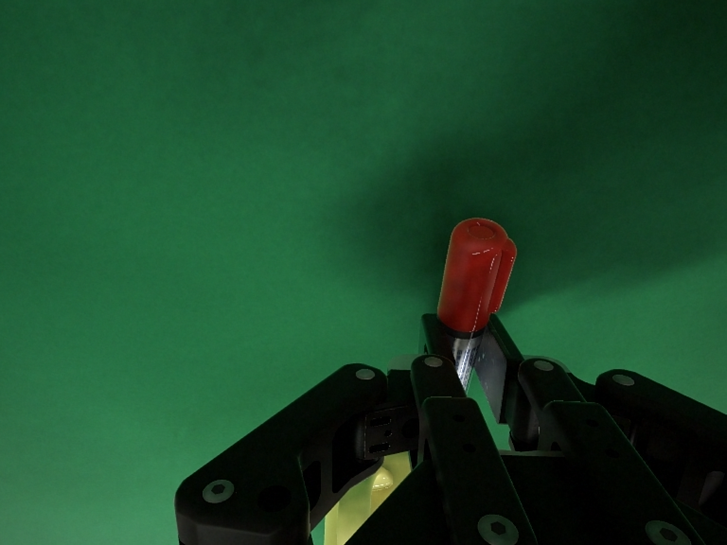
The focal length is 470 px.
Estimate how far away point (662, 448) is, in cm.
11.6
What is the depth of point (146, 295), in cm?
18.1
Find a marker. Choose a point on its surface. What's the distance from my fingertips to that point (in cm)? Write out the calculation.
Where the fingertips would meet: pixel (455, 337), depth: about 17.0 cm
Marker: pixel (490, 247), depth: about 13.1 cm
Ahead = object depth - fingertip depth = 13.1 - 17.0 = -3.9 cm
Right of the fingertips: about 0.2 cm
Down from the fingertips: about -3.1 cm
Total distance = sqrt(ahead^2 + right^2 + down^2) = sqrt((-3.9)^2 + 0.2^2 + (-3.1)^2) = 5.0 cm
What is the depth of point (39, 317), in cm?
18.9
